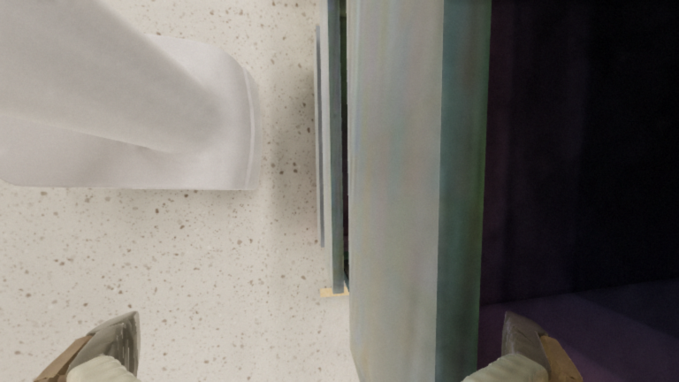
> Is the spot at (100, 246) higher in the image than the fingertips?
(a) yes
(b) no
a
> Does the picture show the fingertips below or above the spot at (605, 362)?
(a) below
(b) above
b
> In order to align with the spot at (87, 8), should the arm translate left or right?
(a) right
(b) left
b
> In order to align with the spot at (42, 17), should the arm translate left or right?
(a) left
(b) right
a
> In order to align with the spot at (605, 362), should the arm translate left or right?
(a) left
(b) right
b
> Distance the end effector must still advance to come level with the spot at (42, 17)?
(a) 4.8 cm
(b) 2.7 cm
a
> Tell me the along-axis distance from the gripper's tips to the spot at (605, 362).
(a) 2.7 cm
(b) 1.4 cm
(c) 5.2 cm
a
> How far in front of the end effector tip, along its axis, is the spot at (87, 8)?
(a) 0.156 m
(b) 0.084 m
b
